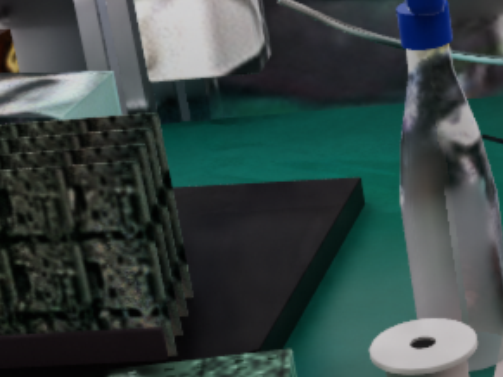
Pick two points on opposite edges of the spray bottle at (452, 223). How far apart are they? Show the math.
Actual size: about 21.4 cm
Edge pixels: (427, 50), (473, 369)
Size in pixels = sqrt((473 - 427)^2 + (369 - 50)^2) = 322 px
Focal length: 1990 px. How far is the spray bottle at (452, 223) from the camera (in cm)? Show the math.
Distance = focal length * actual size / size in pixels = 1990 * 21.4 / 322 = 132.3 cm
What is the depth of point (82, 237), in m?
1.301
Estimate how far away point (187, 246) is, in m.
1.489
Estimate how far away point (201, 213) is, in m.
1.545
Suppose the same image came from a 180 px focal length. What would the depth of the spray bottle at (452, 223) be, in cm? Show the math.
Distance = focal length * actual size / size in pixels = 180 * 21.4 / 322 = 12.0 cm
